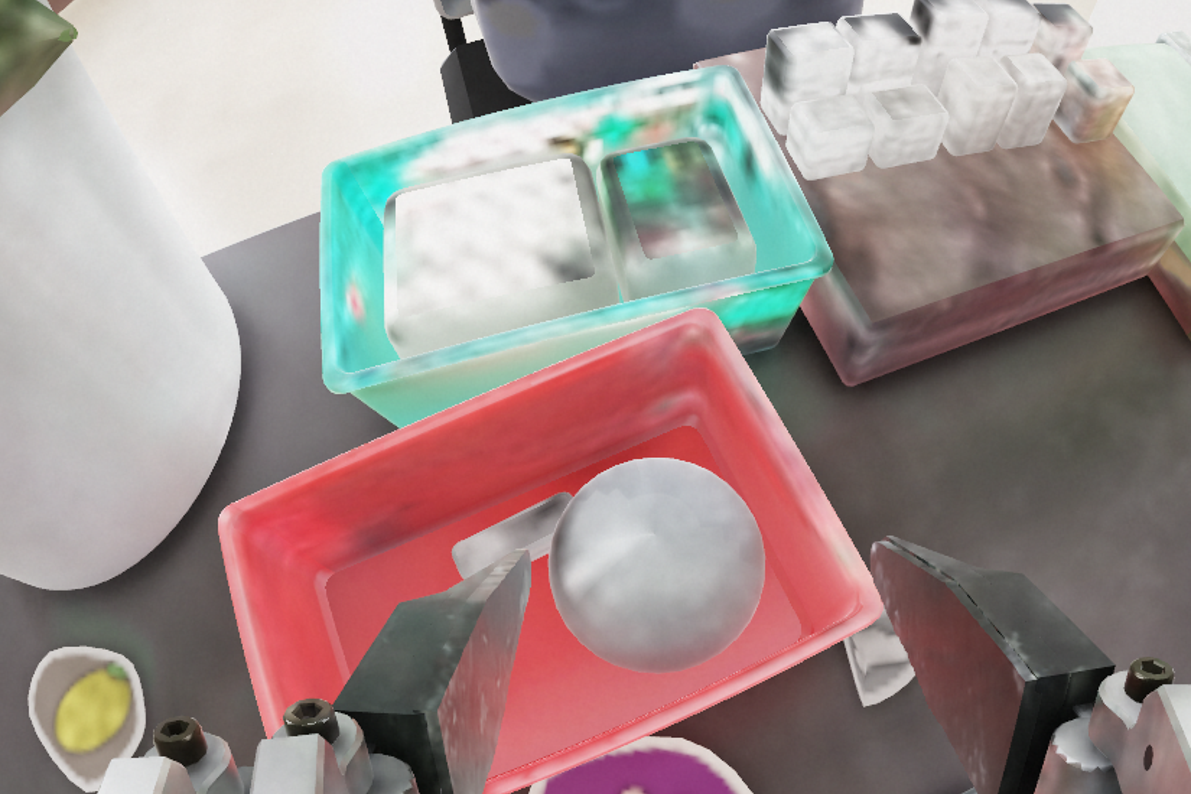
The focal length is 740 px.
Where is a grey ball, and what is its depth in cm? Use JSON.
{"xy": [670, 596], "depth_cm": 16.1}
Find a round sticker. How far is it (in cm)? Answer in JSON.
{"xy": [71, 689], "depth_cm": 20.2}
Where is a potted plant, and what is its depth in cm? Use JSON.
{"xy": [13, 452], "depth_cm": 14.9}
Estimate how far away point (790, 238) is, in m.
0.218
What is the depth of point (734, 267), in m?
0.218
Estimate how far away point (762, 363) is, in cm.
24.8
